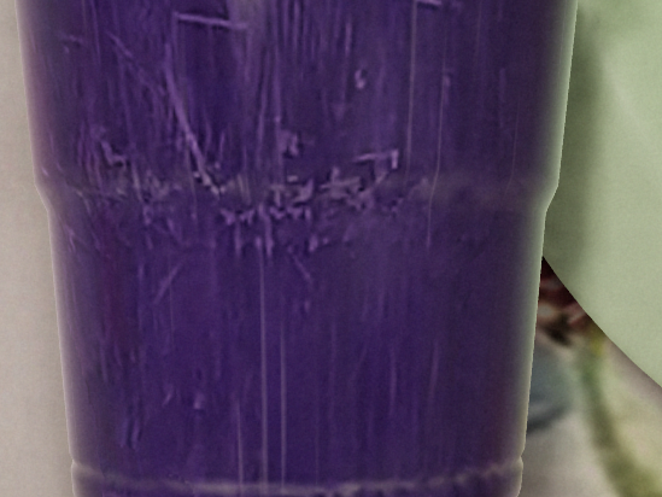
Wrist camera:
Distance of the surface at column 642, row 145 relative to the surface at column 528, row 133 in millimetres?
53 millimetres
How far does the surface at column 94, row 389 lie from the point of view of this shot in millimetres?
113 millimetres
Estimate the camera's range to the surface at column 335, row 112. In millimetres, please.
101 millimetres
